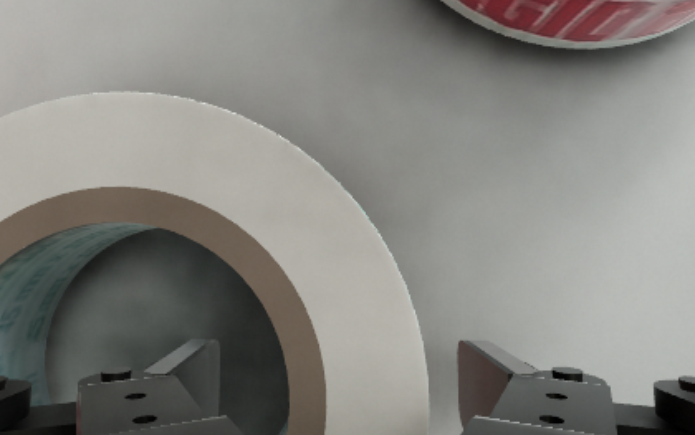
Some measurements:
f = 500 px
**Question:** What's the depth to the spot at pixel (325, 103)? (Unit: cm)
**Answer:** 15.8 cm

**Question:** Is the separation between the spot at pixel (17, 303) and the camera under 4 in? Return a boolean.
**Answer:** false

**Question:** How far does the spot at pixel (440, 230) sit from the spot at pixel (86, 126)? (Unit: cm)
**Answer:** 10.3 cm

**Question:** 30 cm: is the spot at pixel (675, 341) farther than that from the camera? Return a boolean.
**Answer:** false

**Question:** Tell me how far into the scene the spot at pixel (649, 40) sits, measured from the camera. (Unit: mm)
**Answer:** 160 mm

